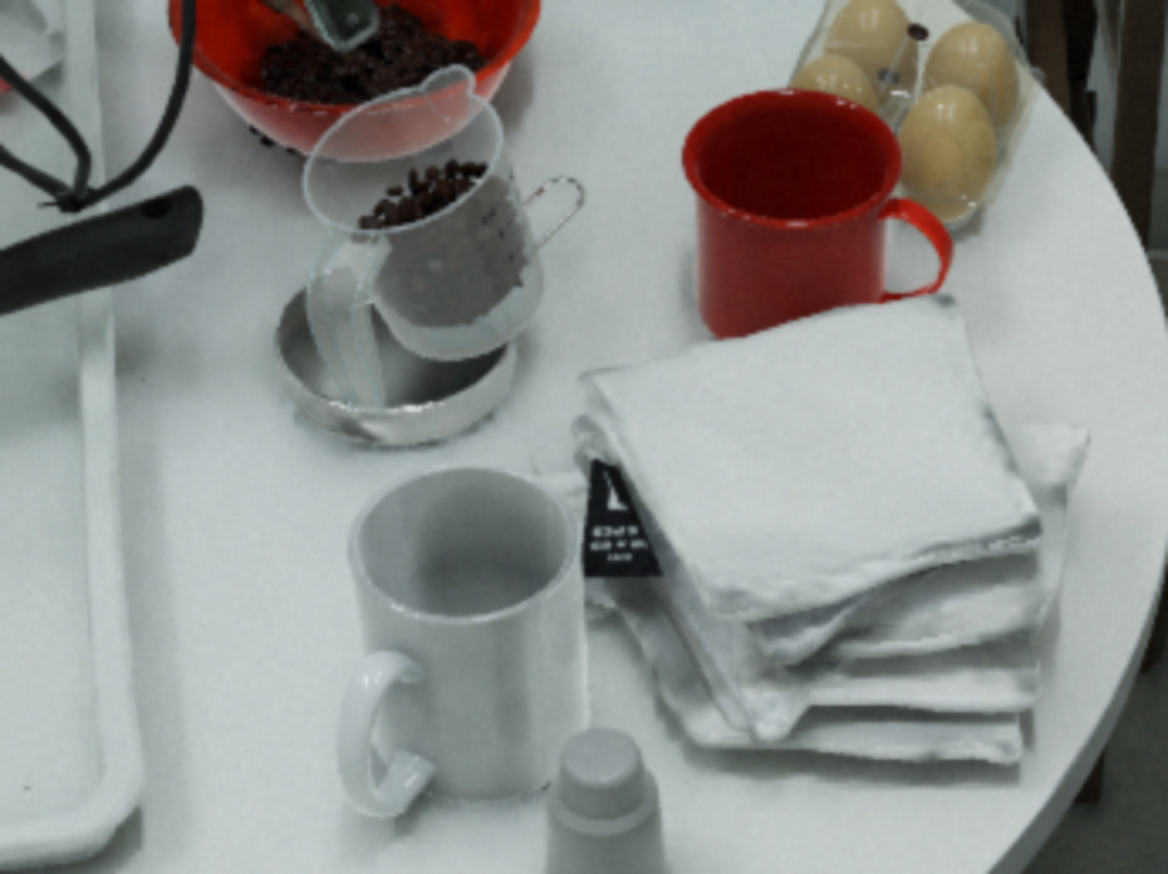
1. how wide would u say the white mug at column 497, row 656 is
Around 8 centimeters, I'd say.
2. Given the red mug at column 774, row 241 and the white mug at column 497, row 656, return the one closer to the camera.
the white mug
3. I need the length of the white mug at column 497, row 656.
Around 12 centimeters long.
